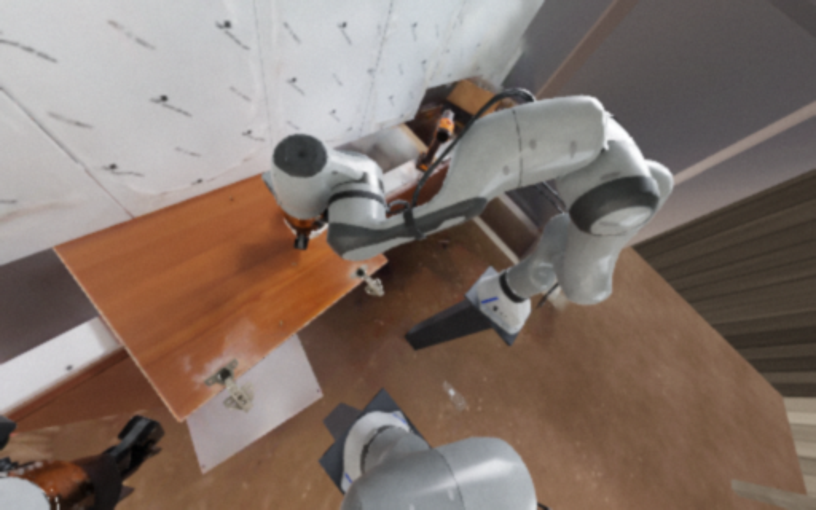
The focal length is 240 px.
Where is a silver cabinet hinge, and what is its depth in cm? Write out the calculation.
Pixel: (227, 378)
Edge pixels: (219, 369), (248, 409)
Apparent size = sqrt((248 - 219)**2 + (409 - 369)**2) = 49 px
Physical size ~ 11.1 cm
Distance = focal length * physical size / apparent size = 240 * 11.1 / 49 = 54.4 cm
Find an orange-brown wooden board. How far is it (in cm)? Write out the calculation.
Pixel: (239, 287)
Edge pixels: (178, 202), (283, 342)
Apparent size = sqrt((283 - 178)**2 + (342 - 202)**2) = 175 px
Physical size ~ 47.8 cm
Distance = focal length * physical size / apparent size = 240 * 47.8 / 175 = 65.6 cm
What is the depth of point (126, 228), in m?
0.588
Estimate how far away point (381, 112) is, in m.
0.988
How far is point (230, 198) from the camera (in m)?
0.711
